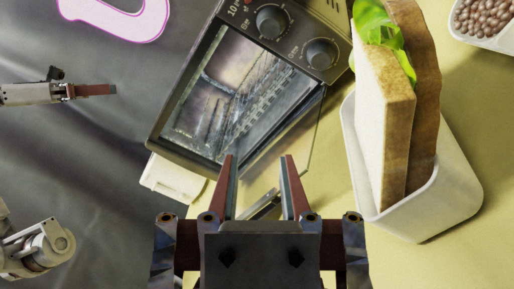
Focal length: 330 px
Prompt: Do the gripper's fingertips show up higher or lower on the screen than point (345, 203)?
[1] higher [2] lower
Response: 1

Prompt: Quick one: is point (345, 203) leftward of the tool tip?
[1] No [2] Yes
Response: 1

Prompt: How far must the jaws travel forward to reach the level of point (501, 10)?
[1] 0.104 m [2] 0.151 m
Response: 1

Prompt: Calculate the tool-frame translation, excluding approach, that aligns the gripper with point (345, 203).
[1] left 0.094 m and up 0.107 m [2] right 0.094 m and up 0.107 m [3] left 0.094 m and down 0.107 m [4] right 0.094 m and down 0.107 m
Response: 4

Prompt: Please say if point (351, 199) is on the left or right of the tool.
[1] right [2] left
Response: 1

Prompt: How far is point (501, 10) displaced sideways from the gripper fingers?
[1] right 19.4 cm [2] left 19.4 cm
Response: 1

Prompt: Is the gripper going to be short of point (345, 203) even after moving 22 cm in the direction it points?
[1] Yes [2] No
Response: 2

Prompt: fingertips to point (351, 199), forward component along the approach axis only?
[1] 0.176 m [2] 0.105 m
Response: 2

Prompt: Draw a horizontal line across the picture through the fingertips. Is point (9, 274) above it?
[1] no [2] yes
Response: 1

